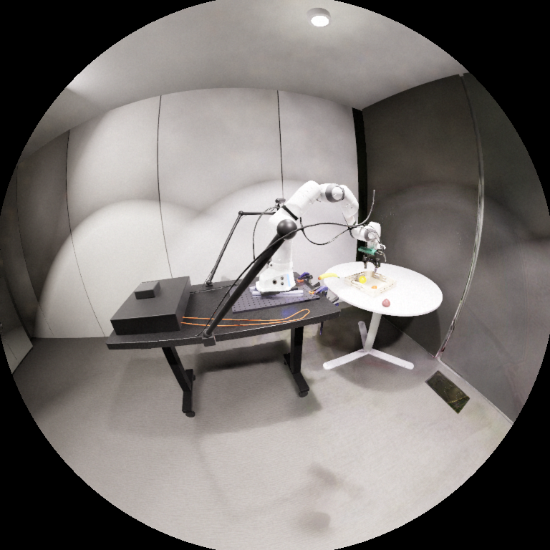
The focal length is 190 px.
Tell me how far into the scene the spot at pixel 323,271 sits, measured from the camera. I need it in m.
Roughly 2.30 m from the viewpoint.
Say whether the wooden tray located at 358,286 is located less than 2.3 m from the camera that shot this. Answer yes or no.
Yes.
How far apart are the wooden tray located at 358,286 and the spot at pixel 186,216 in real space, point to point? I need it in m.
1.60 m
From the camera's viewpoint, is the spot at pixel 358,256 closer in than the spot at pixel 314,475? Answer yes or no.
No.
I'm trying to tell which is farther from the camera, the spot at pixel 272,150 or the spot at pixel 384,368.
The spot at pixel 272,150 is further away.
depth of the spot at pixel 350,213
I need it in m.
1.04 m from the camera.
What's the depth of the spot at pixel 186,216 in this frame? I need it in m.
The spot at pixel 186,216 sits about 1.66 m away.
